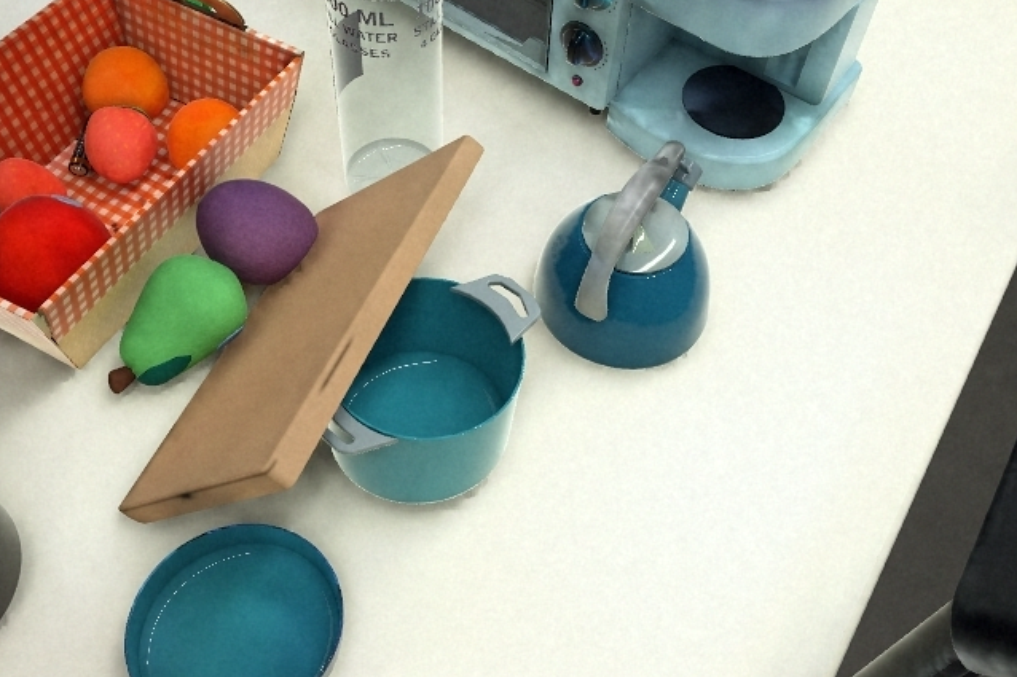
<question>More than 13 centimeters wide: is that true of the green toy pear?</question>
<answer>no</answer>
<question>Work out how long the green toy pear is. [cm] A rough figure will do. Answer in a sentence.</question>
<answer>The true length of the green toy pear, not its pixel size, is 8 centimeters.</answer>
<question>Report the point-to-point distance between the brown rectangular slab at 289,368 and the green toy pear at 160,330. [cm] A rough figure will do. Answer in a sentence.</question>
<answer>The distance of the brown rectangular slab at 289,368 from the green toy pear at 160,330 is about 13 centimeters.</answer>
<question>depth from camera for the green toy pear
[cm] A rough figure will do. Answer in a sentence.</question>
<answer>Measured from the camera, the green toy pear is 70 centimeters away.</answer>
